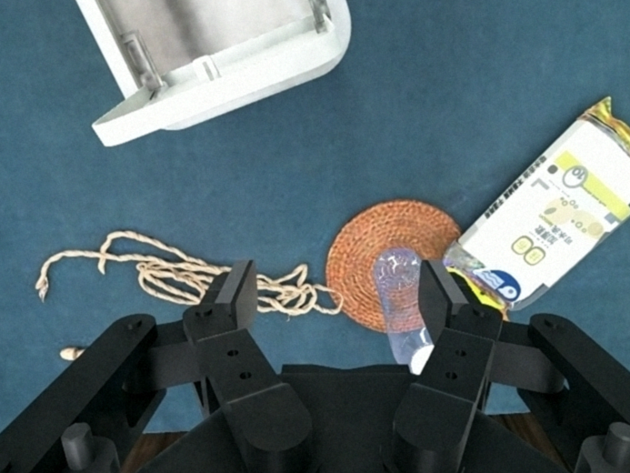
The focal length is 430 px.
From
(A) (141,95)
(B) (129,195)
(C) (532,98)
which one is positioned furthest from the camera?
(B) (129,195)

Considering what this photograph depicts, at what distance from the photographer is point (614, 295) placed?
47.9 centimetres

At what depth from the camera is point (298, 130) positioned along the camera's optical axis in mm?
424

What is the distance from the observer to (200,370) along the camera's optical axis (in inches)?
4.26

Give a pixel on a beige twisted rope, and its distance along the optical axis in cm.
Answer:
(194, 276), 47.9 cm

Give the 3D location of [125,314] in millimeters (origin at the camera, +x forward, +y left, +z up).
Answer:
(503, 220, -90)

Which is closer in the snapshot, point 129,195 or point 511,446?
point 511,446

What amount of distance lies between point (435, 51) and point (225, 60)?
213mm

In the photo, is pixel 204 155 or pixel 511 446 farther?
pixel 204 155

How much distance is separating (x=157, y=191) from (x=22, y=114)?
0.470 ft

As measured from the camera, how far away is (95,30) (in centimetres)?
24.4

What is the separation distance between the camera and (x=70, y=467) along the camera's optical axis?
8.5 centimetres

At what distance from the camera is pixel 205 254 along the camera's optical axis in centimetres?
47.4

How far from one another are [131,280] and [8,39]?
25.6 cm

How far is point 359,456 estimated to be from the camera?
0.078 meters

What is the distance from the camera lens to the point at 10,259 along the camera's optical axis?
0.482m

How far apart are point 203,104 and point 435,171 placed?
307 millimetres

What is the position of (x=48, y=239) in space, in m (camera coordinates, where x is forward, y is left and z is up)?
(0.472, 0.288, -0.003)
